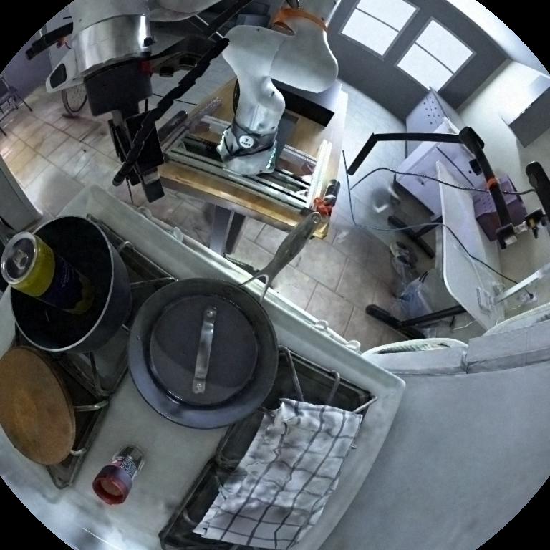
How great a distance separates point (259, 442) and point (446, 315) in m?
1.359

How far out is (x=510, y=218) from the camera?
0.256 meters

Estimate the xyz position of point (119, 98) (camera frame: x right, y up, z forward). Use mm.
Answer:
(-151, 172, 147)

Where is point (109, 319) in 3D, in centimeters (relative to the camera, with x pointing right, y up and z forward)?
(-18.1, -4.9, 21.1)

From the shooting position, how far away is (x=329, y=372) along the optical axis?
36.6 centimetres

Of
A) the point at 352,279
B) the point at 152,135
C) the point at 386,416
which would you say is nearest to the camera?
the point at 152,135

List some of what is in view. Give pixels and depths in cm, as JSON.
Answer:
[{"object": "grey frying pan", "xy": [152, 391], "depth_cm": 26.0}, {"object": "freezer door", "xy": [507, 336], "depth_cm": 25.1}, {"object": "white checkered cloth", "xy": [258, 499], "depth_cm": 23.3}, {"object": "brown round trivet", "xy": [47, 390], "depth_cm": 18.5}, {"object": "glass pot lid", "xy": [216, 348], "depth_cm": 30.6}]

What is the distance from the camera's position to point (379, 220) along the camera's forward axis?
1.888 m

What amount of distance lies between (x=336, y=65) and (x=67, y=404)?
0.729 meters

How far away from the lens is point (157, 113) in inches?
5.52

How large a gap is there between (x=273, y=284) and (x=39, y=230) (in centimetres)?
123.6

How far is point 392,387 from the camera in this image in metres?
0.393

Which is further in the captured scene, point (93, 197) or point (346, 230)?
point (346, 230)

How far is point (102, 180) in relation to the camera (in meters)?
1.239

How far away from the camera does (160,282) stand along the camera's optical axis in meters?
0.302

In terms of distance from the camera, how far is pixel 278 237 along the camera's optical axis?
4.933 ft

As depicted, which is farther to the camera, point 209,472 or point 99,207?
point 99,207

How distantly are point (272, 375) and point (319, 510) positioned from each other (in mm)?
264
